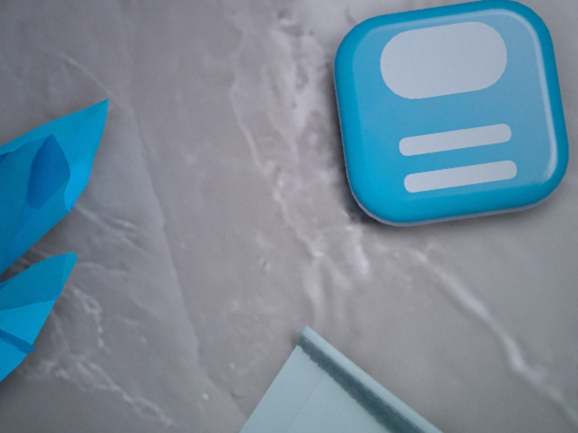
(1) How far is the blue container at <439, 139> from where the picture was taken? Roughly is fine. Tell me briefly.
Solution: 19 inches from the camera.
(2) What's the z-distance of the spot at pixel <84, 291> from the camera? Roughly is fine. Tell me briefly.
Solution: Somewhere near 19 inches.
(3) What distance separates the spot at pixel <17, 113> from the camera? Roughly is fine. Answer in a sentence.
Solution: The depth is 20 inches.
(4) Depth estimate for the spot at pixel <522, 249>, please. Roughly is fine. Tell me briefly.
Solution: Approximately 19 inches.
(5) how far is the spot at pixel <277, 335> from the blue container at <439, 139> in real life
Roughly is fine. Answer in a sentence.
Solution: It comes to 3 inches.
